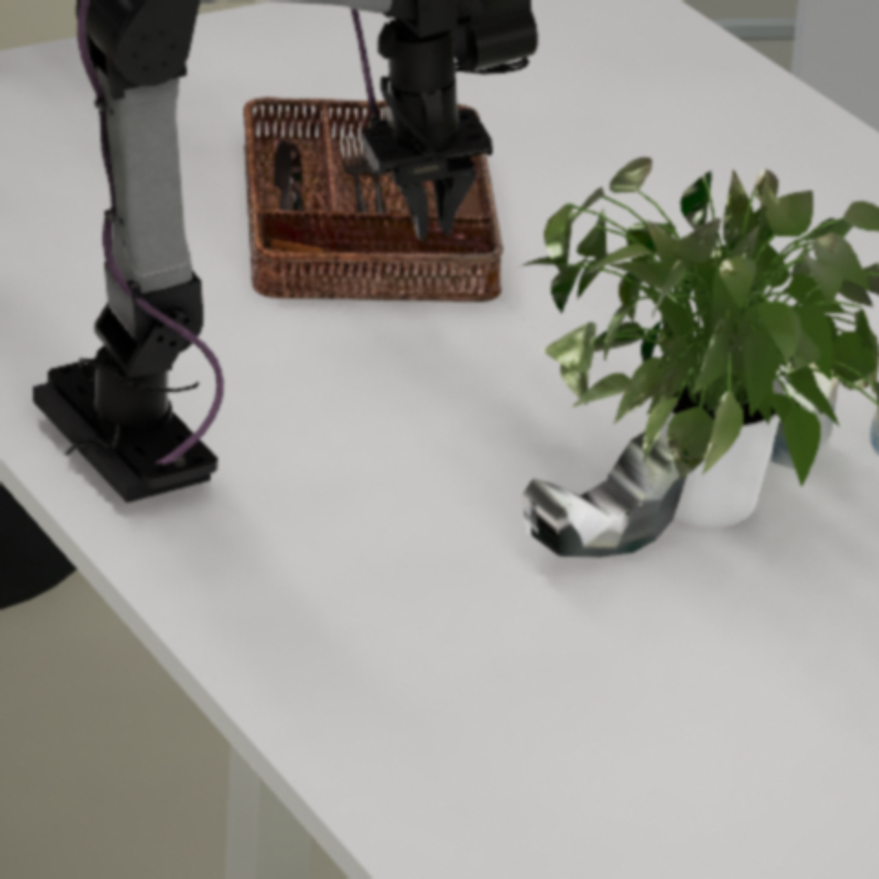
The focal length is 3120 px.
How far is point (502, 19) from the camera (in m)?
2.657
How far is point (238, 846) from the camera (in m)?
2.535
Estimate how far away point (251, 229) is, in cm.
304.4
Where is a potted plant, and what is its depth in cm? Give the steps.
Location: (693, 409)
Edge pixels: (704, 527), (724, 212)
Span in the image = √((724 − 704)² + (527 − 212)²) = 316 px
True span ≈ 27.3 cm
Depth = focal length × true span / span in the image = 3120 × 27.3 / 316 = 269.5 cm
